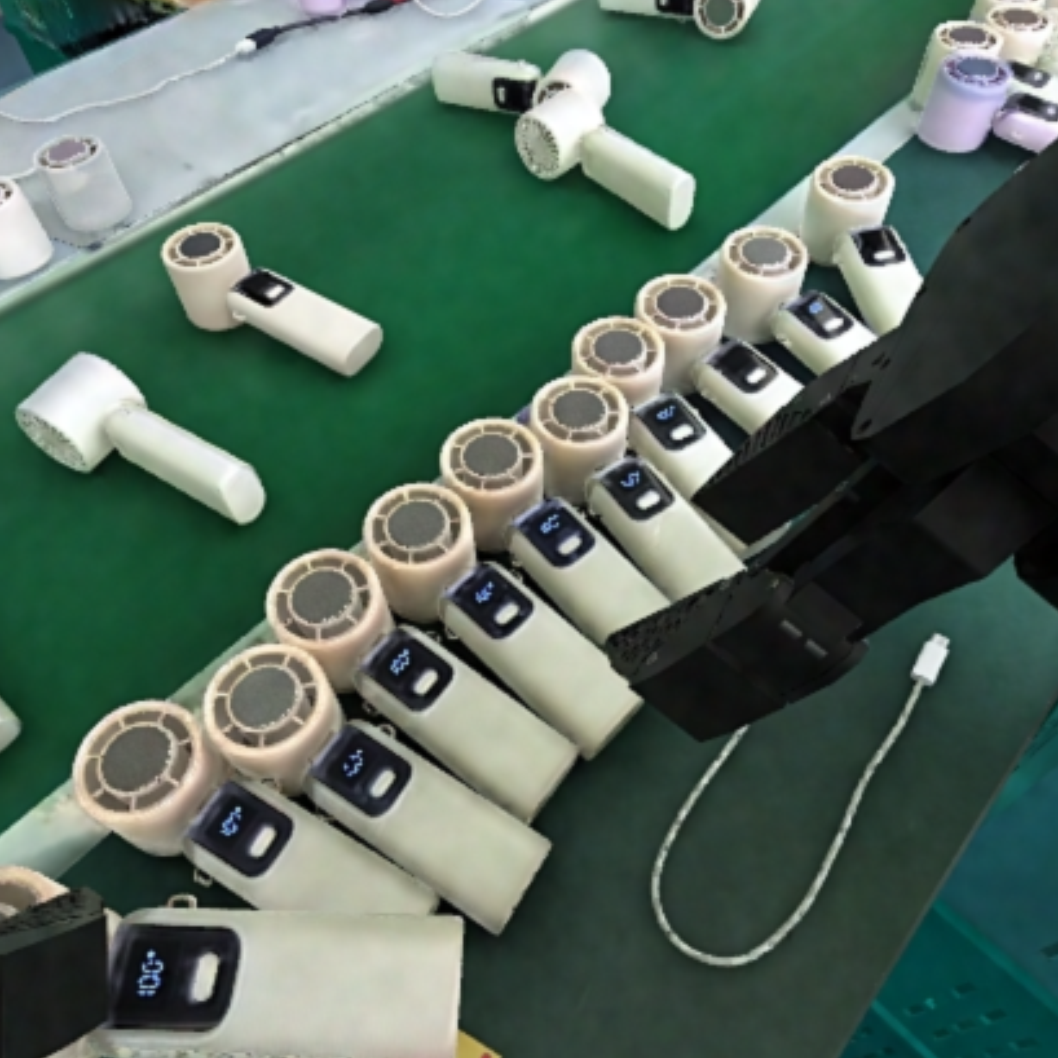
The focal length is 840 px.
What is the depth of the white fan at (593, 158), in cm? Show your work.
Real size ≈ 15.5 cm
Opposite edges: (531, 108), (678, 227)
Size in pixels = √((678 − 531)² + (227 − 108)²) = 189 px
Distance from the camera = focal length × real size ÷ size in pixels = 840 × 15.5 ÷ 189 = 68.9 cm
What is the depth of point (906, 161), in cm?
68.9
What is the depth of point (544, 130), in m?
0.68
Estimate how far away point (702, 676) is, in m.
0.20
